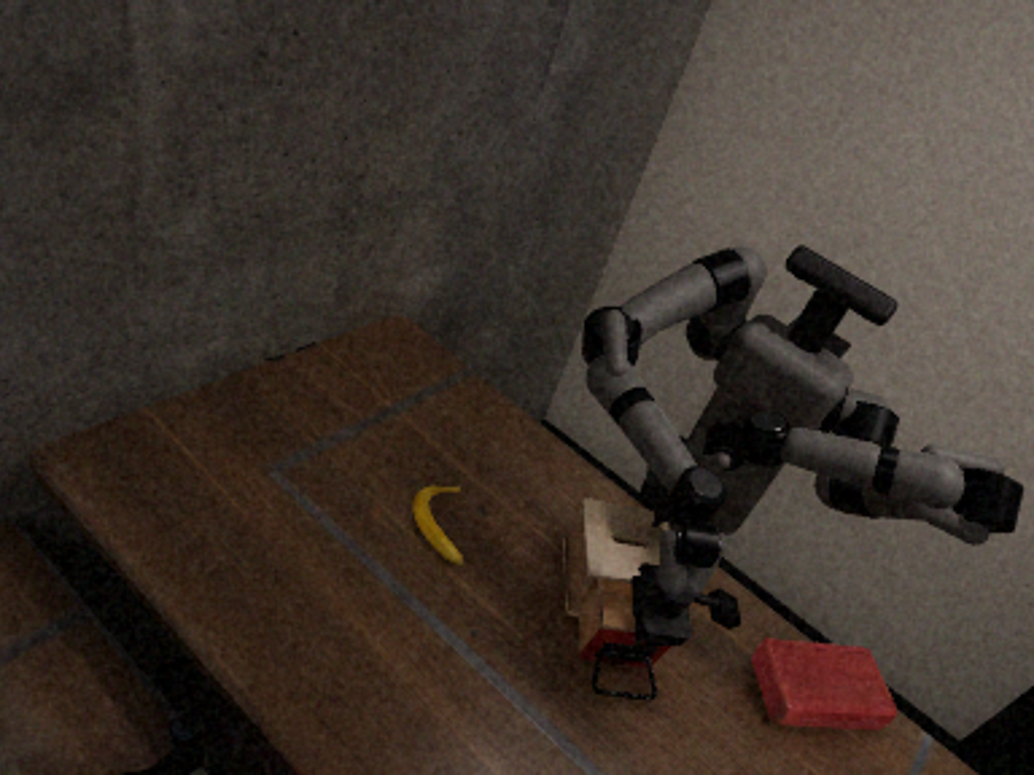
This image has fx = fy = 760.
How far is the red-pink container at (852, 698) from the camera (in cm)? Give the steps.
Physical size ≈ 13.2 cm
Opposite edges: (821, 726), (826, 643)
Size in the image = √((826 − 821)² + (726 − 643)²) = 83 px
Depth = focal length × physical size / size in the image = 760 × 13.2 / 83 = 120.9 cm
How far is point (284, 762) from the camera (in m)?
0.90
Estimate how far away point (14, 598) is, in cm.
106.8
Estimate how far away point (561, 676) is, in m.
1.10
